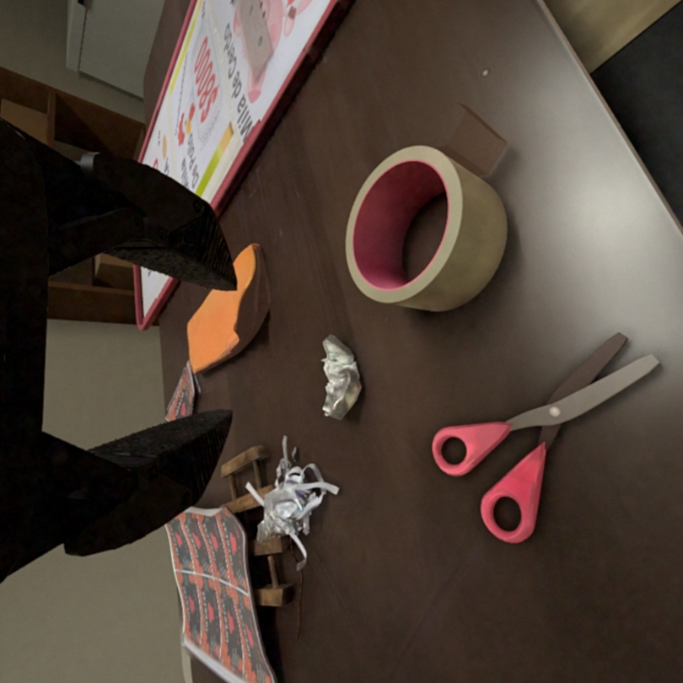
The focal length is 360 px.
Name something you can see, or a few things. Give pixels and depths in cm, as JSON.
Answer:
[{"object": "clear tape strip", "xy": [250, 39], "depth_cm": 46.0}, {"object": "pink handled scissors", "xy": [522, 480], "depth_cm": 19.3}, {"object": "folded orange cloth", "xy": [221, 327], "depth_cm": 51.0}, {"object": "tape roll", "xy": [445, 277], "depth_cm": 19.8}, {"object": "uncut flyer sheet", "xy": [225, 625], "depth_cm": 48.3}]

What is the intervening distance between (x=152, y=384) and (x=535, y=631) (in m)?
2.040

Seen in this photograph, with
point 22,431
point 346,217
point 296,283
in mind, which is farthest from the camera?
point 296,283

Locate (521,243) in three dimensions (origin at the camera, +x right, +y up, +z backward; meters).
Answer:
(0.107, 0.058, -0.207)

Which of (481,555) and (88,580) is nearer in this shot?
(481,555)

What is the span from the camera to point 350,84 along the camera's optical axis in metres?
0.338

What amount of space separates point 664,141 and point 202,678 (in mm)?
1051

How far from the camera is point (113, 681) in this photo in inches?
56.45

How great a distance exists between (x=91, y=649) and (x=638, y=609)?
1967 millimetres

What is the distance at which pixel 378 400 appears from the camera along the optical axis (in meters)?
0.292

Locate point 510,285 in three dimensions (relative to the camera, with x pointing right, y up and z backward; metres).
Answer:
(0.102, 0.034, -0.211)

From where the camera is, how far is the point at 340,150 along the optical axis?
345 mm

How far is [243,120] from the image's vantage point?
19.06 inches

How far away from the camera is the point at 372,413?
0.297 m

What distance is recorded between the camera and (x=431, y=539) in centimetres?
24.7

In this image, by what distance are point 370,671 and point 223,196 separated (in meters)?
0.561

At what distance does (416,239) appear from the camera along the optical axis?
26.8 cm

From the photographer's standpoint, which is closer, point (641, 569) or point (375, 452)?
point (641, 569)
